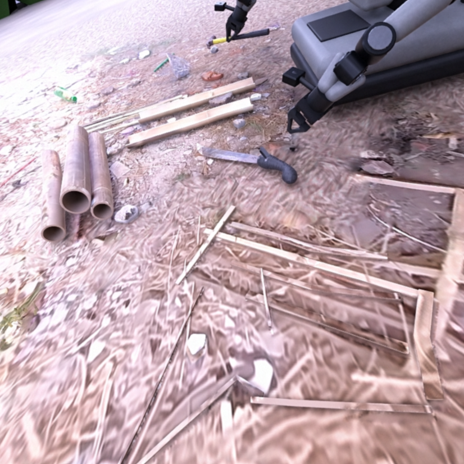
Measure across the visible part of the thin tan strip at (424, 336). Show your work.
Physical span ~ 18.0 cm
Opposite edges: (420, 289), (431, 399)
Span in pixels = sqrt((431 - 420)**2 + (399 - 289)**2) = 111 px
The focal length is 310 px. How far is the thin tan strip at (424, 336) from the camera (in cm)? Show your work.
Distance = focal length * physical span / span in pixels = 310 * 18.0 / 111 = 50.3 cm
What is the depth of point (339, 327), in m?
0.556
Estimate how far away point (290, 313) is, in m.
0.599
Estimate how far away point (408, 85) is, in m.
0.920
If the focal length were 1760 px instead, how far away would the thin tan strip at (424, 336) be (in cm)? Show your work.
Distance = focal length * physical span / span in pixels = 1760 * 18.0 / 111 = 285.4 cm
